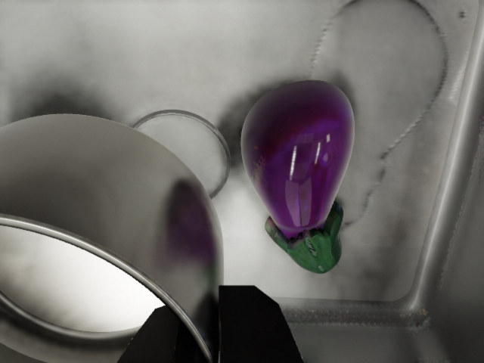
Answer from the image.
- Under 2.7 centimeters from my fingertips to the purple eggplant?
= no
